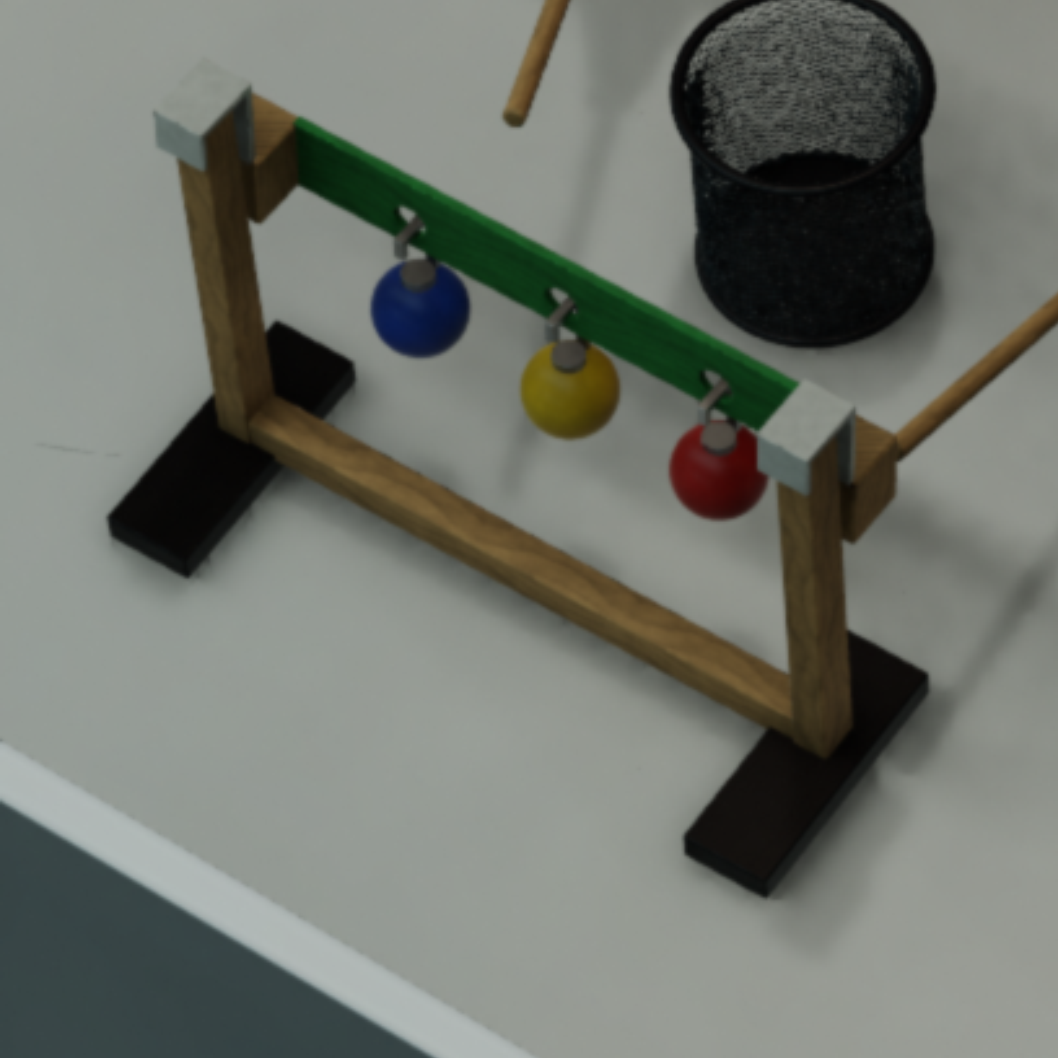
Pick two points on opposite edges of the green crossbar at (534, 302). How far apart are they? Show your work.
Actual size ≈ 27.6 cm
Edges: (161, 101), (894, 496)
Apparent size = sqrt((894 - 161)^2 + (496 - 101)^2) = 833 px
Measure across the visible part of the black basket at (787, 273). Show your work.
Actual size ≈ 8.0 cm
Edges: (693, 165), (922, 165)
Apparent size = 922 - 693 = 229 px
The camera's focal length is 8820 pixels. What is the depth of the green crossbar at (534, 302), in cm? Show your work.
Depth = focal length * actual size / apparent size = 8820 * 27.6 / 833 = 292.2 cm
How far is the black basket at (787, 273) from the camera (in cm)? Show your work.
Depth = focal length * actual size / apparent size = 8820 * 8.0 / 229 = 308.1 cm
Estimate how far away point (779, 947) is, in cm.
295.5
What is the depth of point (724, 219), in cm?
304.6
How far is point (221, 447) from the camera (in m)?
3.049
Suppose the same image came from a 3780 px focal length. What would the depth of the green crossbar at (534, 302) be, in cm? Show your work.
Depth = focal length * actual size / apparent size = 3780 * 27.6 / 833 = 125.2 cm
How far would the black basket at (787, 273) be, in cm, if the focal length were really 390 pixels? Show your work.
Depth = focal length * actual size / apparent size = 390 * 8.0 / 229 = 13.6 cm
